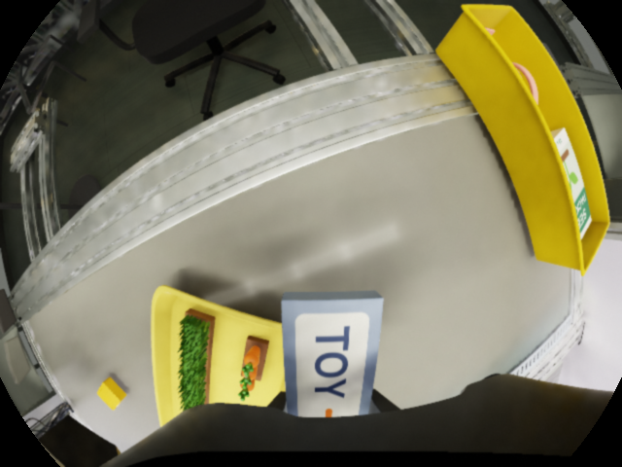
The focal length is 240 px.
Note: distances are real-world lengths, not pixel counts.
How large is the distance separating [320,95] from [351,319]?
20.7 cm

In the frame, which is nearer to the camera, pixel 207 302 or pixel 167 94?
pixel 207 302

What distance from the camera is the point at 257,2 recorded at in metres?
0.463

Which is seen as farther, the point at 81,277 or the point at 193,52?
the point at 193,52

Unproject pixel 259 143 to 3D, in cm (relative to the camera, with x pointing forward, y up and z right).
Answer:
(21.0, 8.6, -5.0)

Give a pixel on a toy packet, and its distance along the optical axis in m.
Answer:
[321,344], 0.092 m

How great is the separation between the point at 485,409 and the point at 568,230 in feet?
0.953

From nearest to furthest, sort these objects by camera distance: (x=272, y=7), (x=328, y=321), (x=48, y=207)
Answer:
(x=328, y=321) → (x=48, y=207) → (x=272, y=7)

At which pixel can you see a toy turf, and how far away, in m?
[195,326], 0.191 m

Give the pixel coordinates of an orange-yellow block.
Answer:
[105, 389]

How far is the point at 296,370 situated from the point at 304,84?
24.0 centimetres

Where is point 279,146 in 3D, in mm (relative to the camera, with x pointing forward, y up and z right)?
(211, 82, -30)

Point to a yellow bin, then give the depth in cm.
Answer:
(486, 69), 14.9 cm

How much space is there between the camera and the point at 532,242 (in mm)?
213

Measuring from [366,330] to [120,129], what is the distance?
4.974 feet

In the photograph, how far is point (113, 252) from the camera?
0.710ft

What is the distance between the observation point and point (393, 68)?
212mm

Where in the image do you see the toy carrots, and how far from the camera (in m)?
[251, 366], 0.174 m

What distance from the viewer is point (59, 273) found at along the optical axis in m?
0.218

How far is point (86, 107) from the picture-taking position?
2.980 feet

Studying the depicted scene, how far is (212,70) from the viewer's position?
2.653 feet

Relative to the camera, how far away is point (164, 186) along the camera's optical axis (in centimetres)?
22.1
